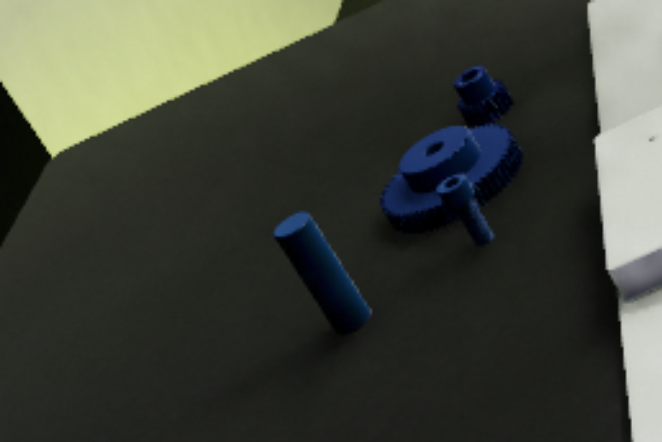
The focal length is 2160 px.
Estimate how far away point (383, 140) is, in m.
0.989
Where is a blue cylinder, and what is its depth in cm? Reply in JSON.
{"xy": [329, 271], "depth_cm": 83.0}
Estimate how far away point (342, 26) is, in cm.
115.4
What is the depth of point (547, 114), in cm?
91.5
